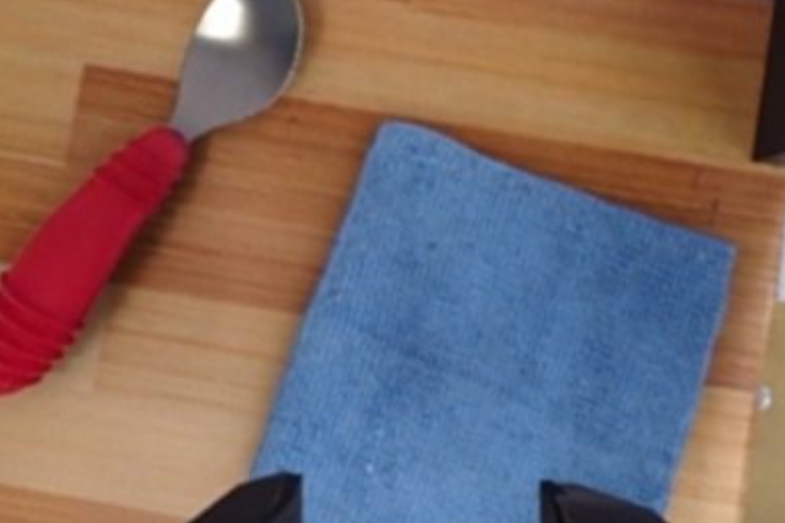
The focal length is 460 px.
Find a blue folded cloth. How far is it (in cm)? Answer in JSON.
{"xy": [413, 393], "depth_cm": 11.8}
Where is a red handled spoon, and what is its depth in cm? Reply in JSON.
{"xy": [52, 280], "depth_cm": 11.2}
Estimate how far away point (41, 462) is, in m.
0.12
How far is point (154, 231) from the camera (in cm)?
12.7
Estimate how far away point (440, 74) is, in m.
0.13
